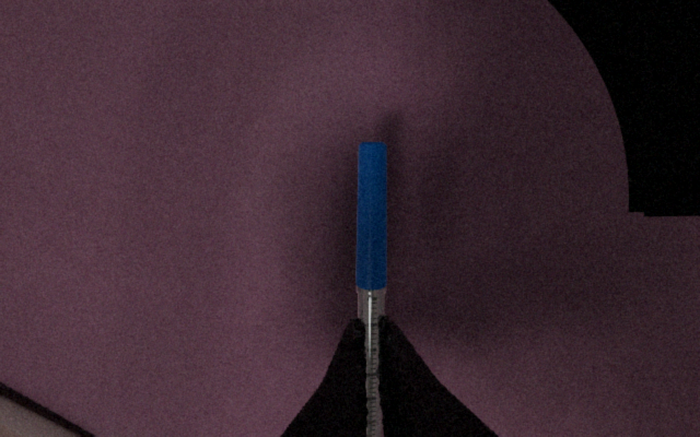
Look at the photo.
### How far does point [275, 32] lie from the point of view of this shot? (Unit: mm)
About 112 mm

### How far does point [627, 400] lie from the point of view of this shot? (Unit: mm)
About 138 mm

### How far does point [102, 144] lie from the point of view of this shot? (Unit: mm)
About 117 mm

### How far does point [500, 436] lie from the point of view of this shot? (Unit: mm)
About 140 mm

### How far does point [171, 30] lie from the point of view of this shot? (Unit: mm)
About 112 mm

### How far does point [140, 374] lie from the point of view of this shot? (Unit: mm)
About 131 mm

